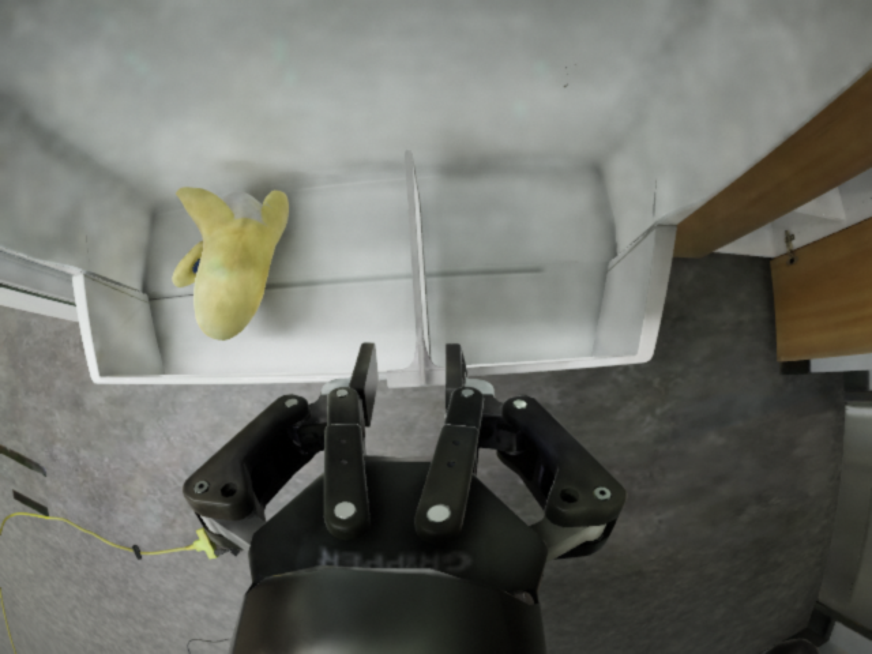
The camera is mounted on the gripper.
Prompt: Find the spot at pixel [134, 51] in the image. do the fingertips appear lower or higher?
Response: Lower.

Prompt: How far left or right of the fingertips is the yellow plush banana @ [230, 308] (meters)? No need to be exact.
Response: Left 0.13 meters.

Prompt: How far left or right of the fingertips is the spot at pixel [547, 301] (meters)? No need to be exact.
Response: Right 0.10 meters.

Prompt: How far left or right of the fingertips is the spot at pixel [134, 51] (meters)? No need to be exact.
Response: Left 0.15 meters.

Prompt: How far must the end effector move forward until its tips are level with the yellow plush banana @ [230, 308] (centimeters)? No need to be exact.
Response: 7 centimeters.

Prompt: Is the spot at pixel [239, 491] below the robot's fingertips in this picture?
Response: Yes.

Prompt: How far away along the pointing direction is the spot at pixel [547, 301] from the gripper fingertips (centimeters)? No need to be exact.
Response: 12 centimeters.

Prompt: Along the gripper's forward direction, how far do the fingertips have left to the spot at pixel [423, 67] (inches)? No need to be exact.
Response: 3 inches.

